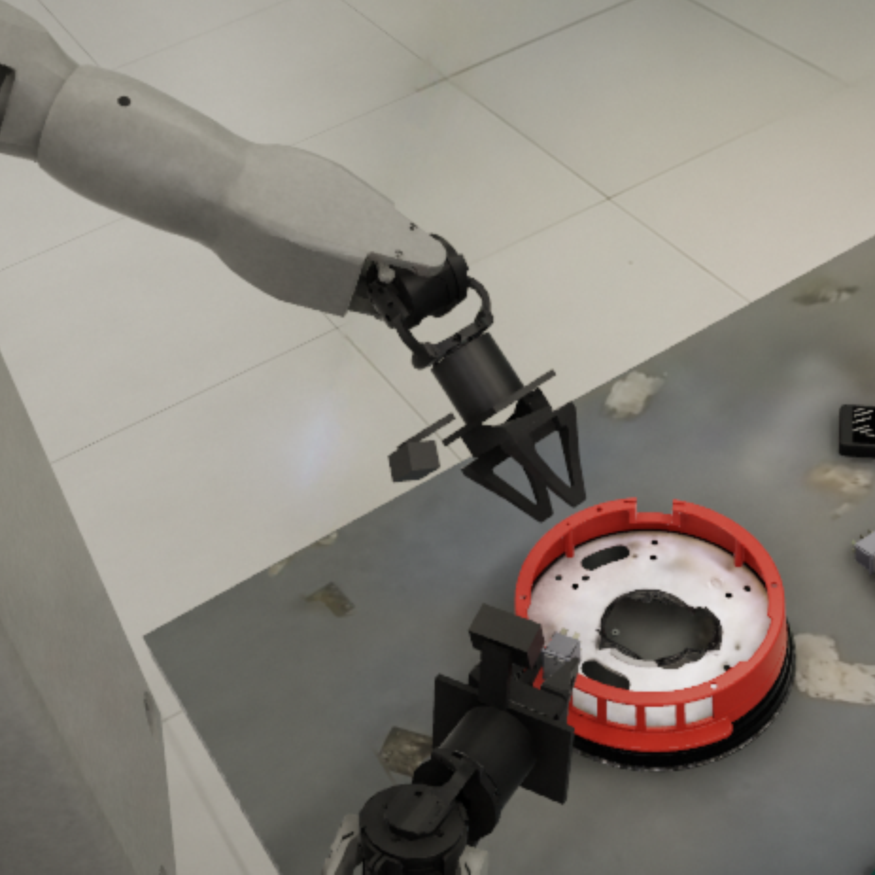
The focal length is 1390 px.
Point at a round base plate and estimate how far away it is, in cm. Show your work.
Location: (696, 549)
Edges: (608, 500), (717, 761)
Size in pixels = √((717 − 608)² + (761 − 500)²) = 283 px
True size ≈ 23.6 cm
Distance = focal length × true size / size in pixels = 1390 × 23.6 / 283 = 115.9 cm
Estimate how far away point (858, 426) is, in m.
1.315
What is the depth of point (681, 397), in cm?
139.4
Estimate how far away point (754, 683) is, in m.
1.077
